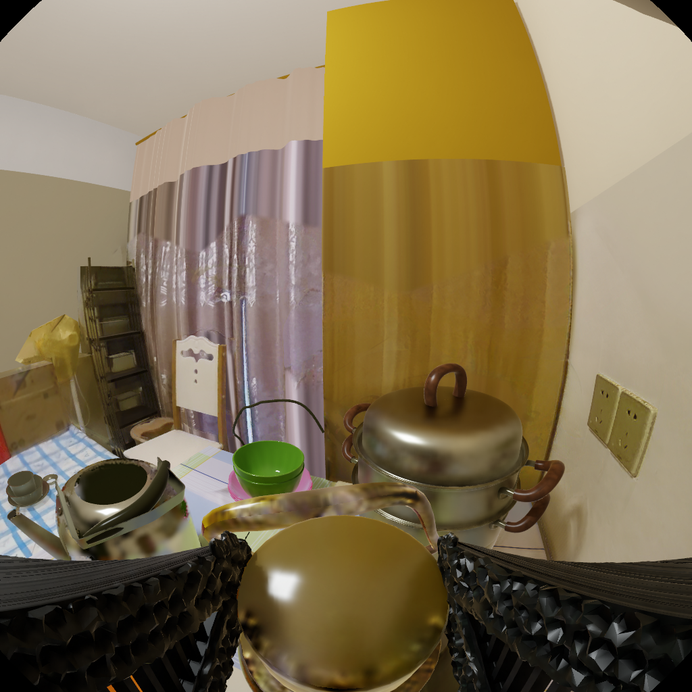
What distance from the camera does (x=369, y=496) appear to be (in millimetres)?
123

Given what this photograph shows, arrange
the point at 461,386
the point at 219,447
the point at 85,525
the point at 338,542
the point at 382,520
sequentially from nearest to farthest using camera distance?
the point at 338,542 → the point at 85,525 → the point at 382,520 → the point at 461,386 → the point at 219,447

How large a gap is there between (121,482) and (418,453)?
1.671 ft

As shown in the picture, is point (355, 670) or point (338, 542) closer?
point (355, 670)

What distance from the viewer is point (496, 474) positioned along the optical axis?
0.353 metres

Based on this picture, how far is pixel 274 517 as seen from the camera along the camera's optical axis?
0.114m

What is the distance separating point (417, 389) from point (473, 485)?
0.669ft

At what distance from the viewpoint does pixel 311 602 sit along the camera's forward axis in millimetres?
52

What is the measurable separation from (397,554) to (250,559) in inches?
1.42

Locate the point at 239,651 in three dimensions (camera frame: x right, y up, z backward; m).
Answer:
(-0.063, -0.181, -0.118)

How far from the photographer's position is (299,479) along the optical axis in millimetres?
597

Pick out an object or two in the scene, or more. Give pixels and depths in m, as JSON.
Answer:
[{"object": "steel steamer tier", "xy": [474, 497], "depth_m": 0.344}, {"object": "white chair", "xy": [206, 395], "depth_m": 1.518}, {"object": "green bowl", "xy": [250, 463], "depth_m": 0.652}]

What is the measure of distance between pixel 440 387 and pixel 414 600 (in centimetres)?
49.9

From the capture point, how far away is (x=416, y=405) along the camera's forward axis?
443 mm

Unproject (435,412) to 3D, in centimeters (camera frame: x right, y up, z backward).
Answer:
(12.2, -9.0, -41.3)

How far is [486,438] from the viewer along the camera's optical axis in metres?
0.354

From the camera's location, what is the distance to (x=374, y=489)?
4.95 inches

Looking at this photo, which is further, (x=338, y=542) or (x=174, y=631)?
(x=338, y=542)
